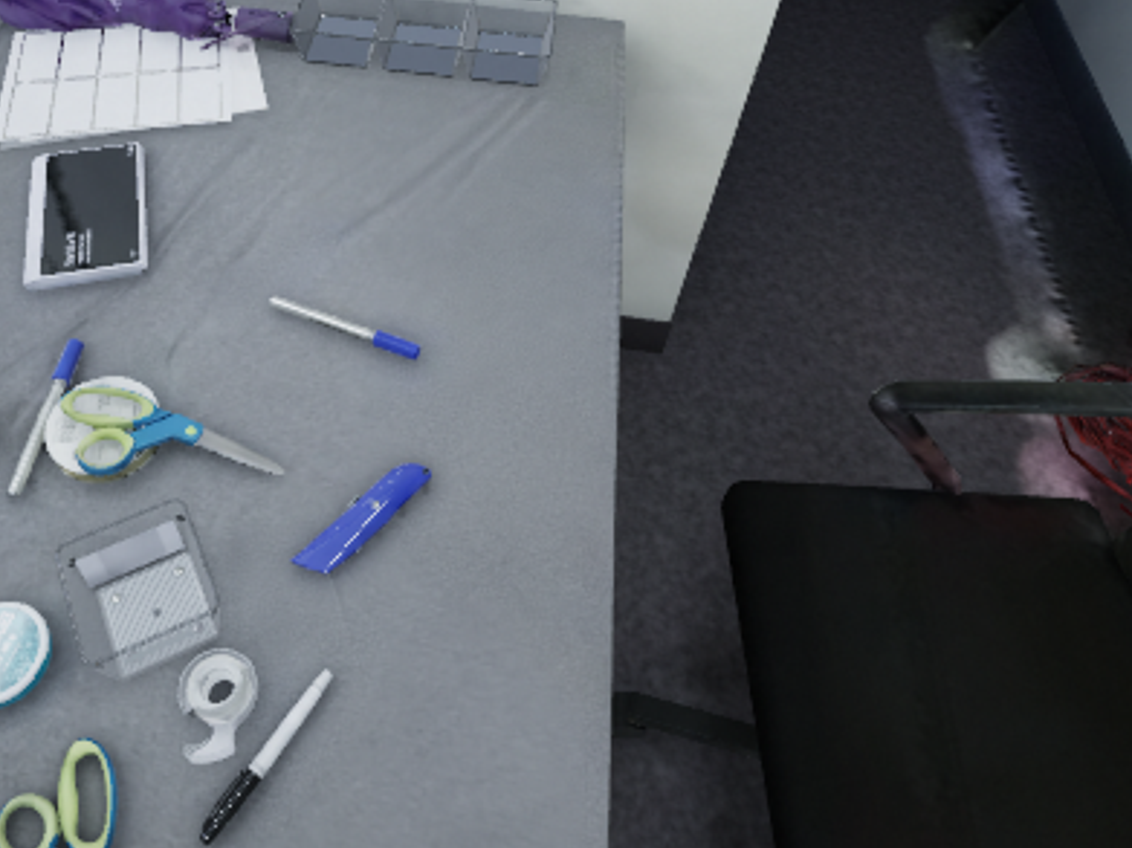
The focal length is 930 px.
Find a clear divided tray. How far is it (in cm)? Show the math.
Pixel: (508, 56)
Edge pixels: (292, 16), (552, 43)
Size in pixels = √((552 - 292)² + (43 - 16)²) = 261 px
Physical size ≈ 33.5 cm
Depth = focal length × physical size / size in pixels = 930 × 33.5 / 261 = 119.4 cm
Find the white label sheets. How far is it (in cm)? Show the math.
Pixel: (79, 68)
Edge pixels: (3, 87), (231, 68)
Size in pixels = √((231 - 3)² + (87 - 68)²) = 229 px
Physical size ≈ 28.0 cm
Depth = focal length × physical size / size in pixels = 930 × 28.0 / 229 = 113.7 cm
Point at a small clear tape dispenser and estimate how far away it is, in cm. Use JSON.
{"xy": [207, 667], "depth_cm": 70.2}
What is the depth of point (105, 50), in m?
1.209
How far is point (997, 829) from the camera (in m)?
0.894
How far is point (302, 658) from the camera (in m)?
0.729
